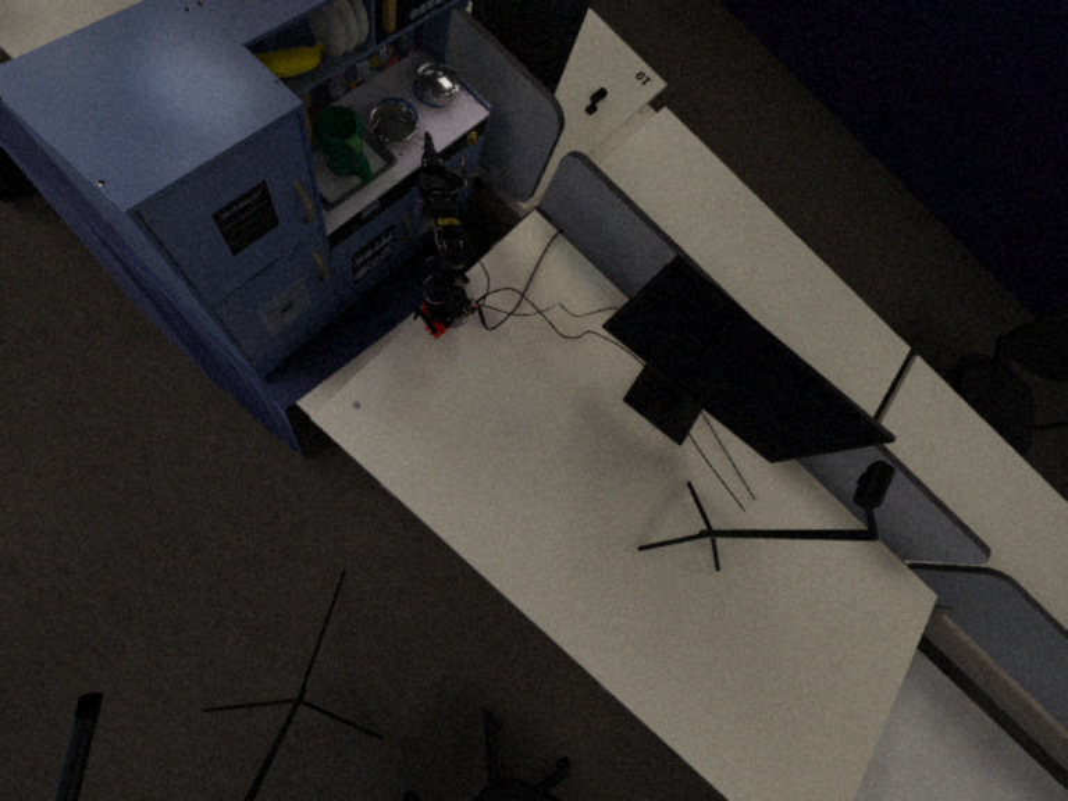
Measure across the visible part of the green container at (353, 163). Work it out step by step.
Real size ~ 10.5 cm
Opposite edges: (321, 156), (371, 168)
Size in the image = sqrt((371 - 321)**2 + (168 - 156)**2) = 51 px
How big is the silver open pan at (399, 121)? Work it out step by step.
Real size ~ 10.4 cm
Opposite edges: (393, 102), (393, 147)
Size in the image = 147 - 102 = 45 px
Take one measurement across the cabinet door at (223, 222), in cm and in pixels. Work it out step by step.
Real size ~ 25.9 cm
Opposite edges: (172, 259), (307, 163)
Size in the image = sqrt((307 - 172)**2 + (259 - 163)**2) = 166 px
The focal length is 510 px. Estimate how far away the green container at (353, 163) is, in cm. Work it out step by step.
Depth = focal length * real size / size in the image = 510 * 10.5 / 51 = 105.0 cm
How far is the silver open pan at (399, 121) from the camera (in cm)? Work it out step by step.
Depth = focal length * real size / size in the image = 510 * 10.4 / 45 = 117.9 cm
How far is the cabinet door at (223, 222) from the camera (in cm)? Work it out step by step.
Depth = focal length * real size / size in the image = 510 * 25.9 / 166 = 79.6 cm
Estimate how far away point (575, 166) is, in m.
1.274
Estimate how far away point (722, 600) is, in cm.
128.2
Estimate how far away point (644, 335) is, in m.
1.145
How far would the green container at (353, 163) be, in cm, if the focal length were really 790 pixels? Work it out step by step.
Depth = focal length * real size / size in the image = 790 * 10.5 / 51 = 162.6 cm
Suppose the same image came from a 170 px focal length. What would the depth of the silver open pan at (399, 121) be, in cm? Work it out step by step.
Depth = focal length * real size / size in the image = 170 * 10.4 / 45 = 39.3 cm
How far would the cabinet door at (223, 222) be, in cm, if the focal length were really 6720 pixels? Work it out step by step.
Depth = focal length * real size / size in the image = 6720 * 25.9 / 166 = 1048.5 cm
